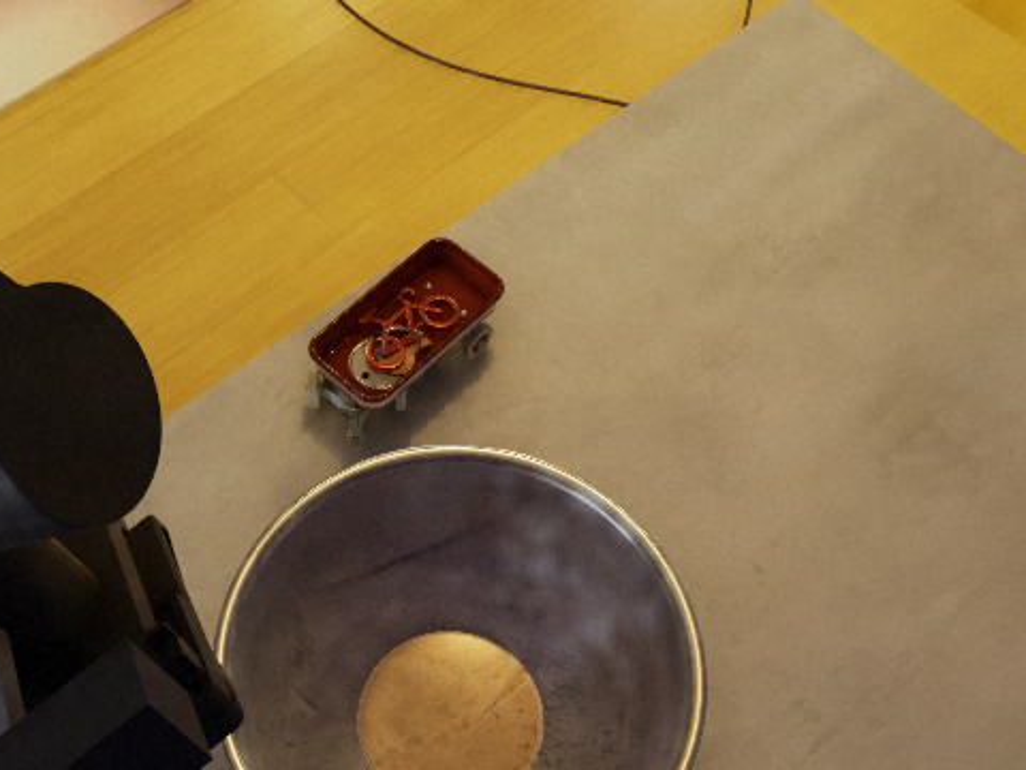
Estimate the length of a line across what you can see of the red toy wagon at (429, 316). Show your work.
Physical span ≈ 10.5 cm
Edges: (330, 399), (489, 267)
Apparent span = sqrt((489 - 330)^2 + (399 - 267)^2) = 207 px
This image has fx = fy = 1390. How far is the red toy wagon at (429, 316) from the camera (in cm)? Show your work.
Distance from the camera = focal length * physical span / apparent span = 1390 * 10.5 / 207 = 70.5 cm
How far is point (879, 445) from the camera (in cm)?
70.1
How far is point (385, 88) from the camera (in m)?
1.861
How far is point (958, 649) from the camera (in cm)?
64.5
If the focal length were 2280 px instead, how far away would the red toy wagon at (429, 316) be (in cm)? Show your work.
Distance from the camera = focal length * physical span / apparent span = 2280 * 10.5 / 207 = 115.7 cm
